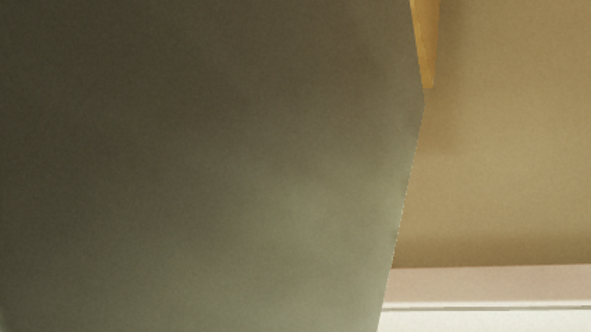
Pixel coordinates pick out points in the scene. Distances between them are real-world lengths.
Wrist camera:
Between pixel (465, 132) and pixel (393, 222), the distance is 1.13 m.
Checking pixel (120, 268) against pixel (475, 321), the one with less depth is pixel (120, 268).
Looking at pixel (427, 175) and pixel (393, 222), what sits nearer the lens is pixel (393, 222).
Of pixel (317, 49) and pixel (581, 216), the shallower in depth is pixel (317, 49).
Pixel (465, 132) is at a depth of 1.49 m.
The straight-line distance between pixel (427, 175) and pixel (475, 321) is 0.26 m.
